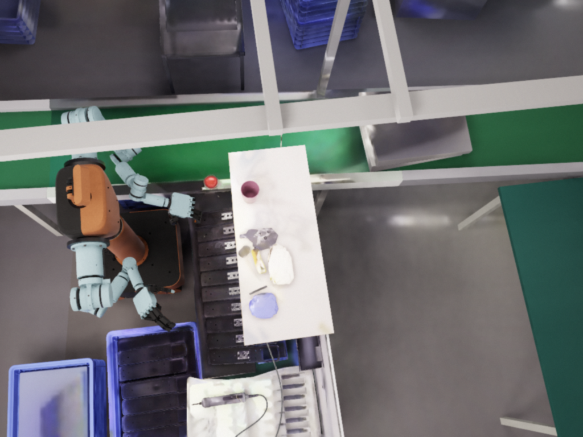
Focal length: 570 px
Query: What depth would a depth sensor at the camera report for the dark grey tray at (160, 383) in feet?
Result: 9.2
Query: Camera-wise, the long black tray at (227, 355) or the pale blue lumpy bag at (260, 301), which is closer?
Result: pale blue lumpy bag
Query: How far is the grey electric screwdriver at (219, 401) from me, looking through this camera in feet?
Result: 8.3
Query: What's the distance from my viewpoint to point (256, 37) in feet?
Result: 5.5
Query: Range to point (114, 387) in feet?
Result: 9.0
